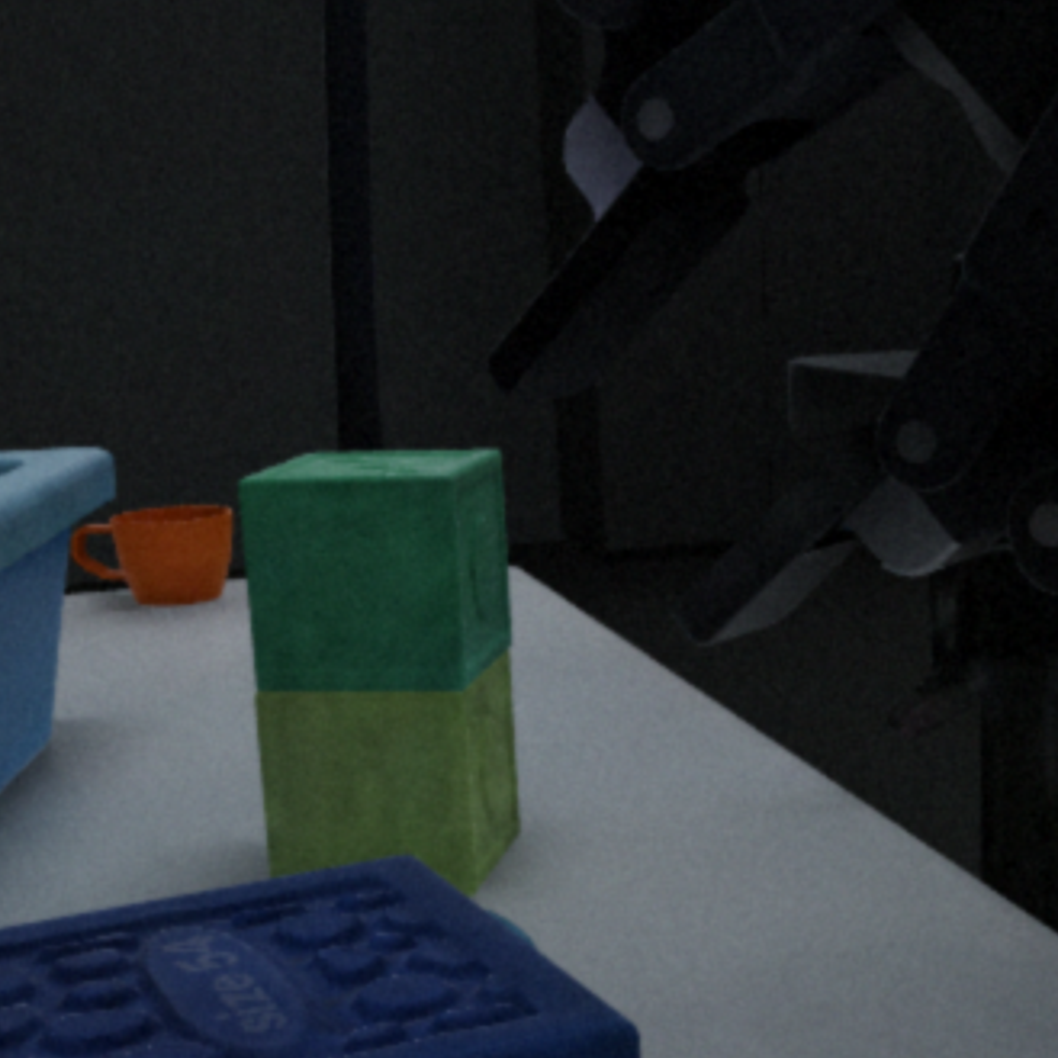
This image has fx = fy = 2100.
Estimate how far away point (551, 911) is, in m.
0.516
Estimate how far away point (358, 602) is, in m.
0.519
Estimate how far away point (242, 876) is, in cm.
55.7
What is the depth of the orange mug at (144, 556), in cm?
102.3
